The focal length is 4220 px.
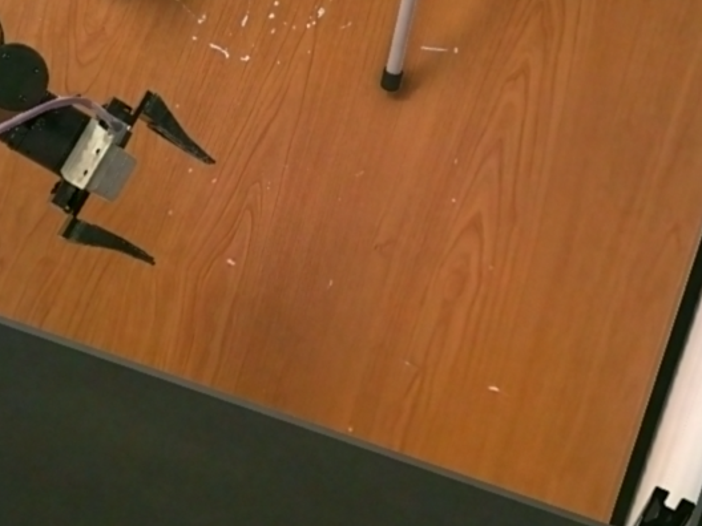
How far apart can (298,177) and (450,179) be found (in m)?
0.134

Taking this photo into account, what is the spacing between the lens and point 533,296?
146.21 inches

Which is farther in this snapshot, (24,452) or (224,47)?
(224,47)

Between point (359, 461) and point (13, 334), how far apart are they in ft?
0.792

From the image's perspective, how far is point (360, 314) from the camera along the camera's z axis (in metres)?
3.703

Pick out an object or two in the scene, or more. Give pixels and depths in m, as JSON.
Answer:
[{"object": "white music stand", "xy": [394, 75], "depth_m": 3.731}]

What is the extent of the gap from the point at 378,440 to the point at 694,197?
358mm

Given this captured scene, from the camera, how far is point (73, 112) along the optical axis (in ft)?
11.377

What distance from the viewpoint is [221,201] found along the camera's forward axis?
372.2 centimetres

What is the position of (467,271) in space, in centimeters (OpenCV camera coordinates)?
(10.2, 0.8, 371.7)

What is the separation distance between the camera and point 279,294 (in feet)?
12.153

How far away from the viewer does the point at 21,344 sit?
109.18 inches

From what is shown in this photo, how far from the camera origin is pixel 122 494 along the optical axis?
3.190 m

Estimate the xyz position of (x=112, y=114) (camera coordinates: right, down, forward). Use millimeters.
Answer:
(-195, -121, 3456)

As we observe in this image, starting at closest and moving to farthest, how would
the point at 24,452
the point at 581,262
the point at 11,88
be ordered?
1. the point at 24,452
2. the point at 11,88
3. the point at 581,262

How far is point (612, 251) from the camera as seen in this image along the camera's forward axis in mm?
3726

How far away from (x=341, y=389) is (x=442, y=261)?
0.482 ft
